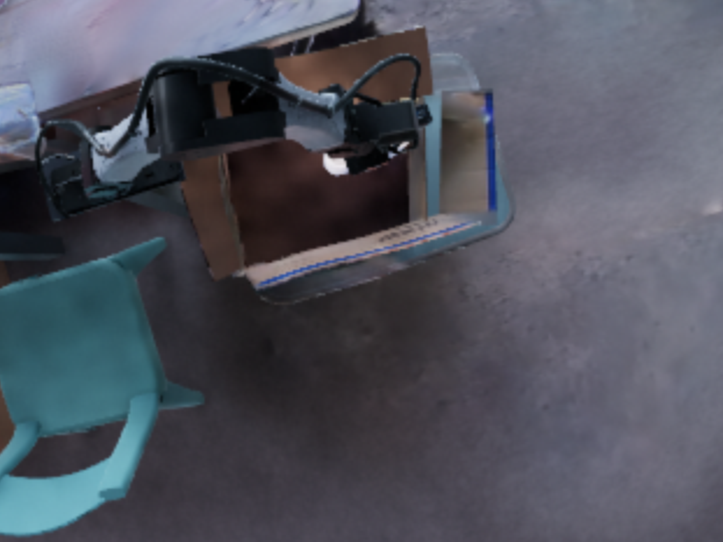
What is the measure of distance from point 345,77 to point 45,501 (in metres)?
0.922

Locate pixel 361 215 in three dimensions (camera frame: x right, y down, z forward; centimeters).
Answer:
(0.0, -12.0, 140.5)

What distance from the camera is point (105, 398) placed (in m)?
1.273

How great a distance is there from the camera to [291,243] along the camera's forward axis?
1394 millimetres

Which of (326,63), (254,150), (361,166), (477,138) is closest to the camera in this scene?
(361,166)

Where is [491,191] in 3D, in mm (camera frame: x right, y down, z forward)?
(253, -148, 1238)

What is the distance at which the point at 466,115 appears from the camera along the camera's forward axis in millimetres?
1225

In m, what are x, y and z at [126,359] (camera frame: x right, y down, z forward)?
(-0.476, 0.191, 1.274)

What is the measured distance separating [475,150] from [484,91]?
0.114 metres

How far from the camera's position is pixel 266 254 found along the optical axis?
1.390 meters

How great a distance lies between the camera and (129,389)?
127.5 cm

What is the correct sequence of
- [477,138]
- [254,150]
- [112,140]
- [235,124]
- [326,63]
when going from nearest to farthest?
[235,124], [112,140], [326,63], [477,138], [254,150]

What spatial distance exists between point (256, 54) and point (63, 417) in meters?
1.007

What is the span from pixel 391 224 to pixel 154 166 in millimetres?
618

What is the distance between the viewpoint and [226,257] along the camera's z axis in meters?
1.134

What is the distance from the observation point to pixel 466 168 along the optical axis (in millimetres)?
1234

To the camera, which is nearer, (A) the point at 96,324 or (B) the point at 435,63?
(A) the point at 96,324

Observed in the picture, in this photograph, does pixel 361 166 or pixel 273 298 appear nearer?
pixel 361 166

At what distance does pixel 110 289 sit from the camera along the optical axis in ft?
4.151

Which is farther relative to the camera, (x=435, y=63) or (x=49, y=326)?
(x=435, y=63)

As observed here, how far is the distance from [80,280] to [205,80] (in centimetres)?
82.9

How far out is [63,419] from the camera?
1264 millimetres

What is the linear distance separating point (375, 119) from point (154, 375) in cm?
74.8
